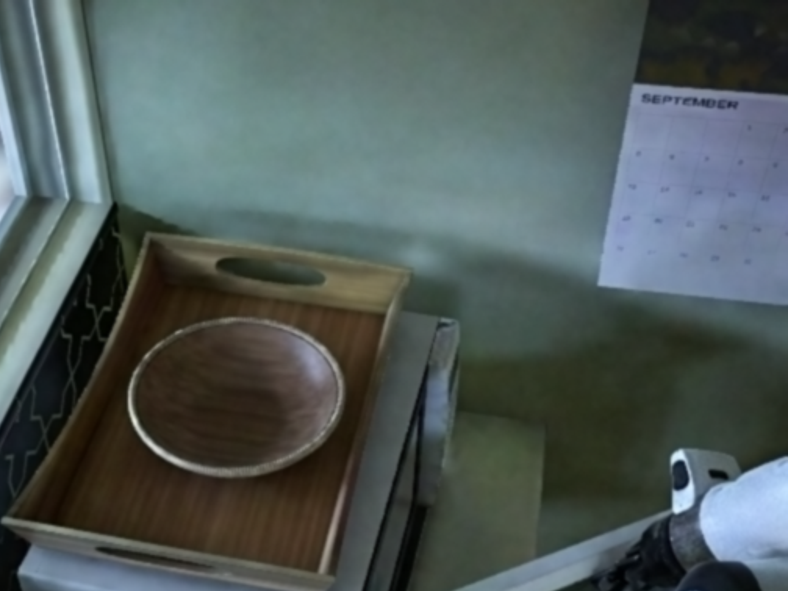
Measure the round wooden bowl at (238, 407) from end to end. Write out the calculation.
Actual size ≈ 25.2 cm
Edges: (128, 397), (345, 397)
Size in the image = 345 - 128 = 217 px
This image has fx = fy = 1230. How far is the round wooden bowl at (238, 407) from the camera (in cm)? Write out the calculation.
Depth = focal length × actual size / size in the image = 1230 × 25.2 / 217 = 142.8 cm
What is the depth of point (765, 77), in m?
1.391
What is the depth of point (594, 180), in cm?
155.2
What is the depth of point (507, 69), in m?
1.469
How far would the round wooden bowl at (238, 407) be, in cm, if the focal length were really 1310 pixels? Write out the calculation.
Depth = focal length × actual size / size in the image = 1310 × 25.2 / 217 = 152.1 cm
